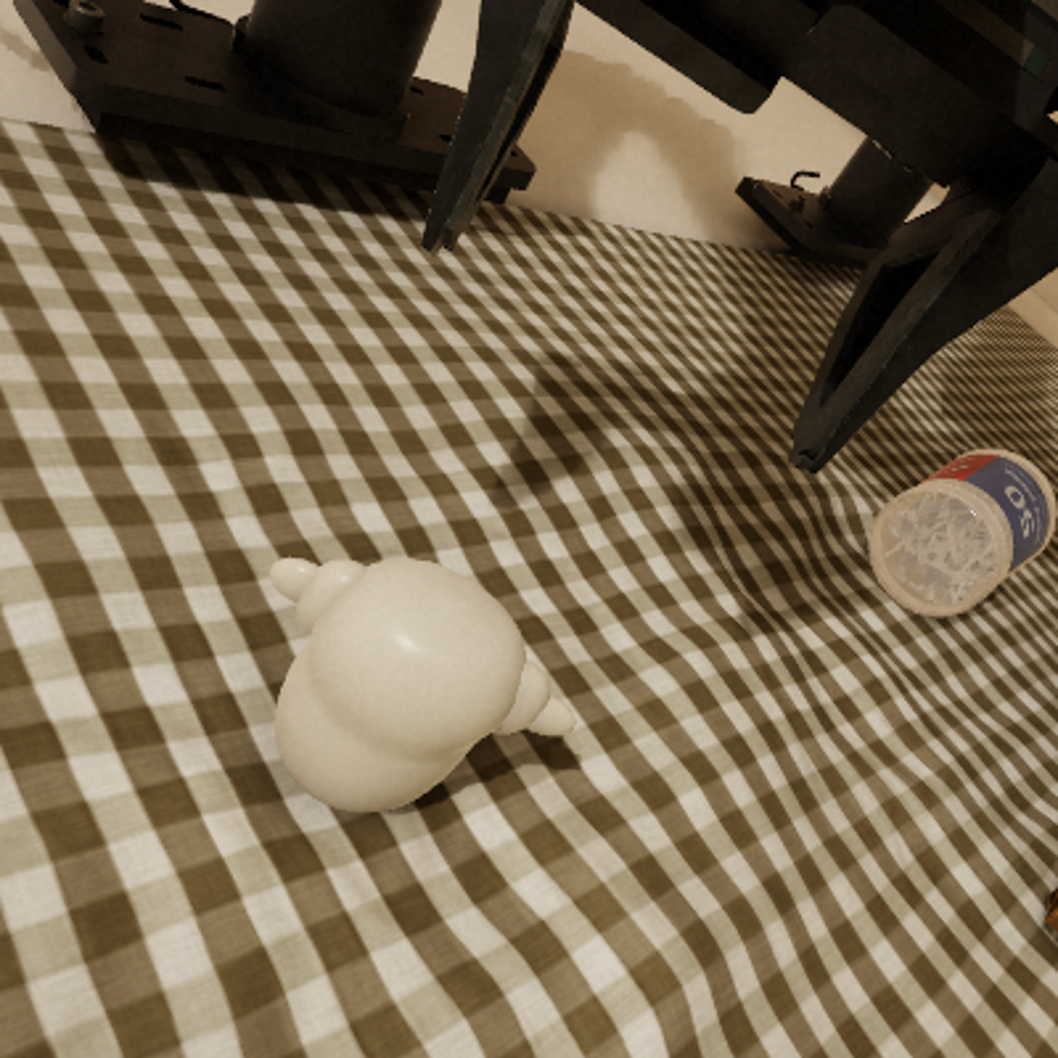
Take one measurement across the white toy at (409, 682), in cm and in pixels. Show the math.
Real size ~ 5.9 cm
Endpoints: (283, 686), (546, 678)
Size in pixels = sqrt((546 - 283)**2 + (686 - 678)**2) = 263 px
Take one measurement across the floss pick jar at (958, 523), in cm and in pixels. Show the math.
Real size ~ 6.0 cm
Endpoints: (928, 476), (997, 584)
Size in pixels = sqrt((997 - 928)**2 + (584 - 476)**2) = 128 px
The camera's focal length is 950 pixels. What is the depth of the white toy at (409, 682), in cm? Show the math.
Depth = focal length * real size / size in pixels = 950 * 5.9 / 263 = 21.3 cm
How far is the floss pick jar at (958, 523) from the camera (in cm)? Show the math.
Depth = focal length * real size / size in pixels = 950 * 6.0 / 128 = 44.5 cm
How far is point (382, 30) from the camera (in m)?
0.351
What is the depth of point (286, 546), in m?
0.265
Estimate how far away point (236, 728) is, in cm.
22.4
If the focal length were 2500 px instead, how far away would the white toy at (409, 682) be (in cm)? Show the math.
Depth = focal length * real size / size in pixels = 2500 * 5.9 / 263 = 56.1 cm
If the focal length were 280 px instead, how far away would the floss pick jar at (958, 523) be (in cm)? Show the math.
Depth = focal length * real size / size in pixels = 280 * 6.0 / 128 = 13.1 cm
